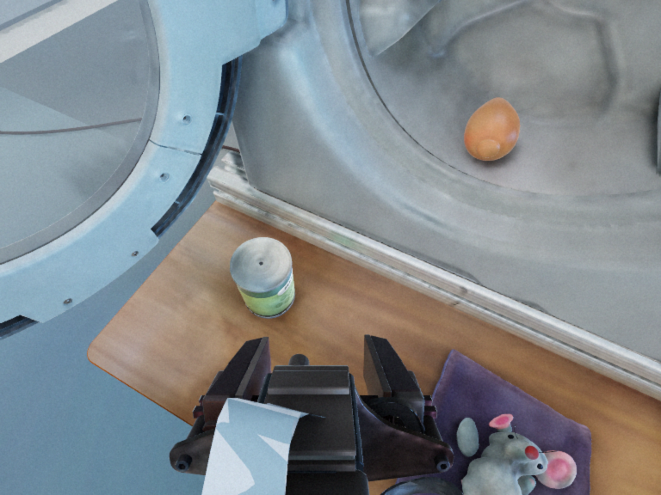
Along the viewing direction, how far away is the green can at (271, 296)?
22.9 centimeters
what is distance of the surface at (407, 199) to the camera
22.1 centimeters
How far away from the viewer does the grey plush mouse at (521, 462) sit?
19.4 centimeters
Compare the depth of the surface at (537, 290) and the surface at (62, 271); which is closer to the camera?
The surface at (62, 271)
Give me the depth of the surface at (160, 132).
14.7 centimeters
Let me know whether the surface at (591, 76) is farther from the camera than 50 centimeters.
No
